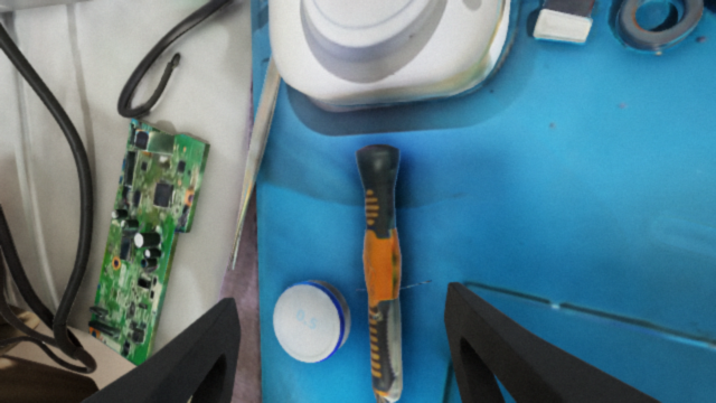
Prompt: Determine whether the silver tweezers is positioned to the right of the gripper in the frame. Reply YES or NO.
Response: NO

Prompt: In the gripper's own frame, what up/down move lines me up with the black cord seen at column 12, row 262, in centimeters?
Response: down by 7.6 cm

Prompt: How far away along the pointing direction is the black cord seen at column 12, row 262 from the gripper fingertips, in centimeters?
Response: approximately 13.1 cm

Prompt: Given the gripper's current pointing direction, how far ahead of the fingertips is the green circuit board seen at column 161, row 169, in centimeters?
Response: approximately 12.9 cm

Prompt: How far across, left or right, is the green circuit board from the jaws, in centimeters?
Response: left by 10.3 cm

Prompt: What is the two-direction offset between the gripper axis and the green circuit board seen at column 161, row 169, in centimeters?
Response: left by 10.3 cm, down by 1.1 cm

